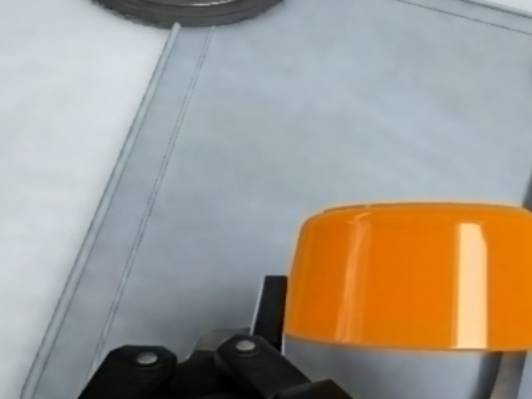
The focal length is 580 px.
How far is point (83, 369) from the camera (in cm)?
21.7
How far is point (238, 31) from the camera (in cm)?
33.5
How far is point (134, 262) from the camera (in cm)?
24.4
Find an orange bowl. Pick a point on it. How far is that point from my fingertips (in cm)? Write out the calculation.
Where the fingertips would meet: pixel (410, 301), depth ~ 16.9 cm
Orange bowl: pixel (345, 271), depth ~ 12.8 cm
Forward = object depth - fingertip depth = 12.8 - 16.9 = -4.1 cm
Right of the fingertips ~ -2.2 cm
Down from the fingertips ~ -0.8 cm
Distance = sqrt(forward**2 + right**2 + down**2) = sqrt((-4.1)**2 + (-2.2)**2 + (-0.8)**2) = 4.7 cm
